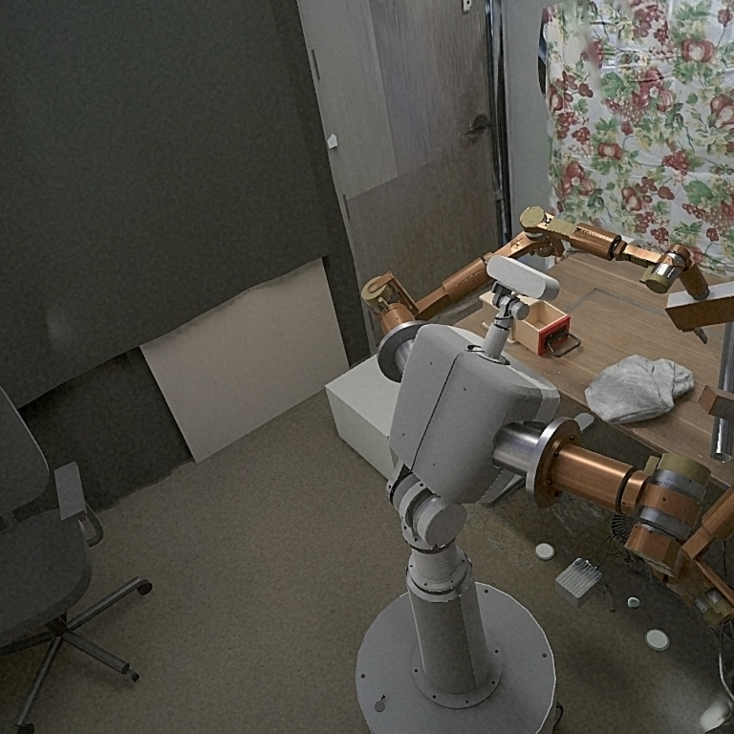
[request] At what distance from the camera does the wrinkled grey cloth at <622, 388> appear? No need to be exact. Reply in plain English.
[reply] Close to 5 feet.
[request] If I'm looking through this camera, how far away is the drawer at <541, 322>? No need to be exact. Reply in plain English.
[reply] Around 7 feet.
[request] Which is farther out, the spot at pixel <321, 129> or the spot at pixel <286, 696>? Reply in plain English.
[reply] The spot at pixel <321, 129> is more distant.
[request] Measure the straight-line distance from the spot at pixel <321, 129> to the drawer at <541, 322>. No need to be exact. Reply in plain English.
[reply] The distance is about 5 feet.
